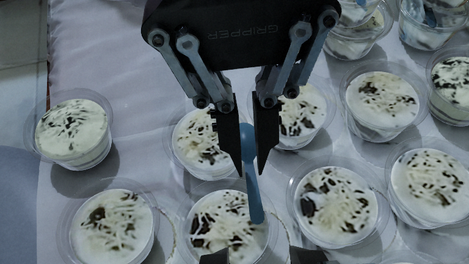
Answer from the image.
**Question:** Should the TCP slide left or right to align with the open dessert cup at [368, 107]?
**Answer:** The lateral correction needed for the open dessert cup at [368, 107] is to the right.

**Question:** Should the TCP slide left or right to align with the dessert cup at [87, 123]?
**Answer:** The lateral correction needed for the dessert cup at [87, 123] is to the left.

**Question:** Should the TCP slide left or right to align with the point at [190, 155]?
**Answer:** The lateral correction needed for the point at [190, 155] is to the left.

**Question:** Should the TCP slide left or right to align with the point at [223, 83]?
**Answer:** The lateral correction needed for the point at [223, 83] is to the left.

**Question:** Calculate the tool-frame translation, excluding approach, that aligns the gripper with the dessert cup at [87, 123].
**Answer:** The alignment correction needed for the dessert cup at [87, 123] in the tool frame is 0.144 m left and 0.071 m up.

